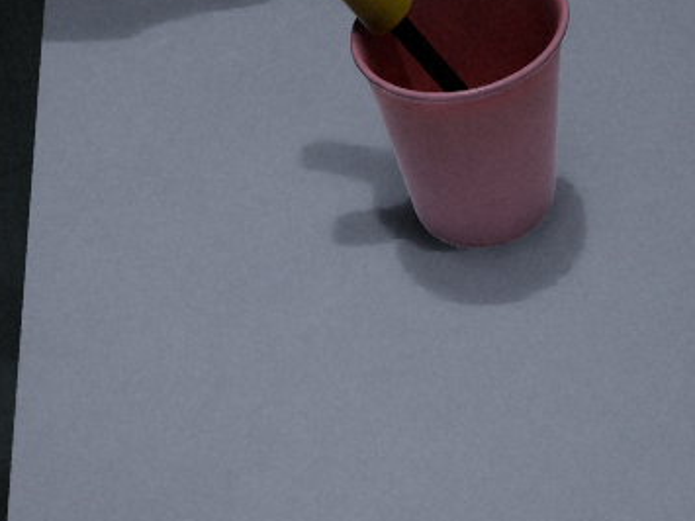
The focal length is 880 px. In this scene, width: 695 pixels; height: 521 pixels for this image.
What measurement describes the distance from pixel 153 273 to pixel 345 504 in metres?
0.13

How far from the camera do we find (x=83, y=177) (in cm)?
39.9

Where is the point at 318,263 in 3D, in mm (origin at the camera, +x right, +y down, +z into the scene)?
(-11, 1, 339)

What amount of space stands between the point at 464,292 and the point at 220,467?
0.10m

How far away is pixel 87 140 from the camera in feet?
1.36

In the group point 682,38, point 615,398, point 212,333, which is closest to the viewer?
point 615,398

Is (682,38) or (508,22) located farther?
(682,38)

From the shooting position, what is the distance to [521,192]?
0.30 m

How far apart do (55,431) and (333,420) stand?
10.4 centimetres

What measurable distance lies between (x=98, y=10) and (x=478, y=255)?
275mm

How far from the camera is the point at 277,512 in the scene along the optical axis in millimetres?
282

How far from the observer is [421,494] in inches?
10.83

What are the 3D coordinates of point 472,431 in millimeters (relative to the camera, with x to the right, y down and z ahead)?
(40, 55, 284)

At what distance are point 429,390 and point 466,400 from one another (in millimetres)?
13

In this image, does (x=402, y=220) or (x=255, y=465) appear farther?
(x=402, y=220)

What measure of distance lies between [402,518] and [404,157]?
0.12m

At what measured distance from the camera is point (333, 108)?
38.9 centimetres

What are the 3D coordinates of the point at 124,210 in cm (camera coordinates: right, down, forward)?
(-9.7, -2.2, 38.0)

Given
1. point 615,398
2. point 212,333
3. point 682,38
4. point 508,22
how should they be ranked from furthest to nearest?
point 682,38
point 212,333
point 508,22
point 615,398

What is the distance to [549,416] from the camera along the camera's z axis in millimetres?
281

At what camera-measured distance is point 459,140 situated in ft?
0.90

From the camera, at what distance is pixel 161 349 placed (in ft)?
1.08

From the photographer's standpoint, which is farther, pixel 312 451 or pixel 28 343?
pixel 28 343
